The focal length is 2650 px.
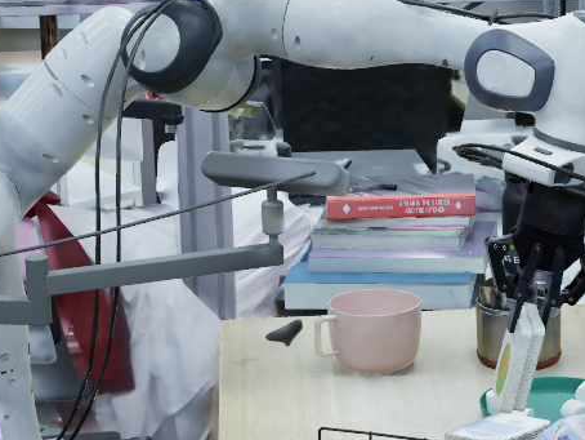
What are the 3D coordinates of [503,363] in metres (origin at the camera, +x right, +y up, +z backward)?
(0.235, -0.159, -2.948)

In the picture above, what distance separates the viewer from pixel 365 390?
11.524 feet

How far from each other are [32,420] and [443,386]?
598 millimetres

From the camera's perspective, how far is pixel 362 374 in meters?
3.58

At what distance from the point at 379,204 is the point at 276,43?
1.04m

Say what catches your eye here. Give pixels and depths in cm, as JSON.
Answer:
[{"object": "red-spined book", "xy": [432, 201], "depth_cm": 399.8}, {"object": "pink mug", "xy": [362, 328], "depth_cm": 353.4}]

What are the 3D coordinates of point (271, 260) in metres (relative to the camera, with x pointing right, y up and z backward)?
(-0.023, -0.043, -2.833)

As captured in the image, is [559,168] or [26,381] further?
[26,381]

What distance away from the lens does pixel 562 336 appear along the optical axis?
145.79 inches

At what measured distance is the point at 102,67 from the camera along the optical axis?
10.043ft

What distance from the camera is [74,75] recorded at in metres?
3.06

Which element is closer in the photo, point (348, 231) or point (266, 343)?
point (266, 343)

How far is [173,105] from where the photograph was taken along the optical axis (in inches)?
143.61

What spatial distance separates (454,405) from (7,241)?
0.68 metres

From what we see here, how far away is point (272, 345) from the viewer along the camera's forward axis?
371.7cm

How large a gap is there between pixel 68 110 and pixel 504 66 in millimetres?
537

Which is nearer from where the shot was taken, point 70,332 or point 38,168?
point 38,168

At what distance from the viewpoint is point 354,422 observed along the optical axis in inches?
133.53
